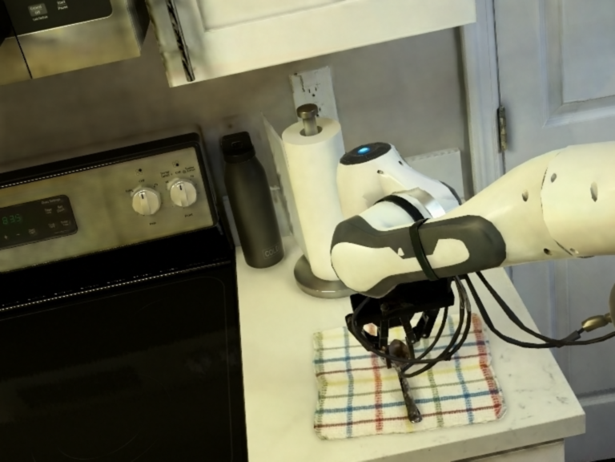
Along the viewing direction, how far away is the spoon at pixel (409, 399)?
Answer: 1.23 m.
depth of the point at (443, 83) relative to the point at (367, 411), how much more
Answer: 0.35 m.
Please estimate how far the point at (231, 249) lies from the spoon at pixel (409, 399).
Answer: 0.60 m.
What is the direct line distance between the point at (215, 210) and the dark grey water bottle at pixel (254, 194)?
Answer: 0.08 m.
